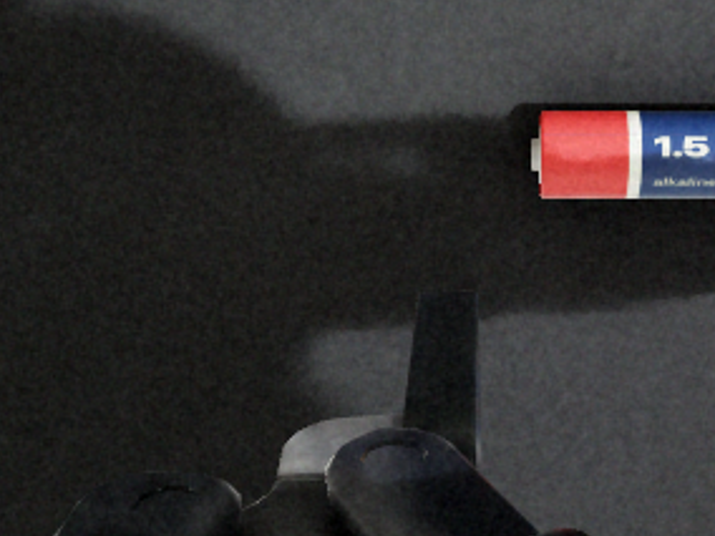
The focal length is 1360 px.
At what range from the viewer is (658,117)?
8.28 inches

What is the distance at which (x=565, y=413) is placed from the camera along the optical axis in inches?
9.59

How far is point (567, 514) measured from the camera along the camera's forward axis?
252 millimetres

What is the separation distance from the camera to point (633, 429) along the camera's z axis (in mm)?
243

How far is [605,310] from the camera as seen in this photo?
0.234 m

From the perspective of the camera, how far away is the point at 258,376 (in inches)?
9.71

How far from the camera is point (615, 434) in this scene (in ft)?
0.801

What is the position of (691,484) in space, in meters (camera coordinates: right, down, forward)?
(0.061, 0.040, 0.247)

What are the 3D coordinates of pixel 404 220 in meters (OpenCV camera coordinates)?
(0.008, -0.008, 0.231)

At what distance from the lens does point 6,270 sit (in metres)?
0.243

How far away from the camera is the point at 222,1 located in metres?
0.219

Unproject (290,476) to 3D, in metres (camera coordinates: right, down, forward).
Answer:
(-0.006, 0.019, 0.130)
